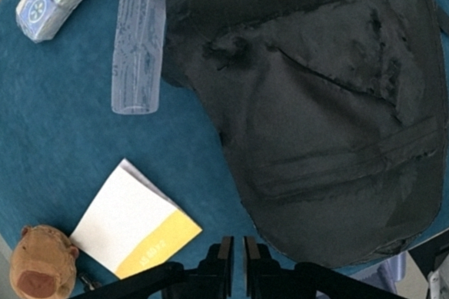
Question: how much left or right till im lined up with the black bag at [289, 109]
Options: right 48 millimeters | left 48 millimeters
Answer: right 48 millimeters

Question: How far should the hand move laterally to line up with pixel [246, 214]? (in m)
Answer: right 0.011 meters

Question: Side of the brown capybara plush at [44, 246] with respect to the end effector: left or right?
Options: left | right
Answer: left

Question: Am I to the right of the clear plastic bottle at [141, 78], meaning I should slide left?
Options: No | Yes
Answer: Yes

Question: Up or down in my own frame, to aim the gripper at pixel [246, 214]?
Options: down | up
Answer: down

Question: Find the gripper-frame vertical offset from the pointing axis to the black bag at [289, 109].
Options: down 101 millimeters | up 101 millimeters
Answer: up 101 millimeters

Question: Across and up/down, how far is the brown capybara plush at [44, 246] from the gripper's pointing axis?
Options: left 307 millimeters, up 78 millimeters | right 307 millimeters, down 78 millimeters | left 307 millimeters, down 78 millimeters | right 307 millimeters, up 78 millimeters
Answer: left 307 millimeters, down 78 millimeters

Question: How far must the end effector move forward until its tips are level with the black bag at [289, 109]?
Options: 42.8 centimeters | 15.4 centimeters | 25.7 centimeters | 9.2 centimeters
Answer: 9.2 centimeters

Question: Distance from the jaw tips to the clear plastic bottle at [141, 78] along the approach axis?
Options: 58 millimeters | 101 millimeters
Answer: 101 millimeters

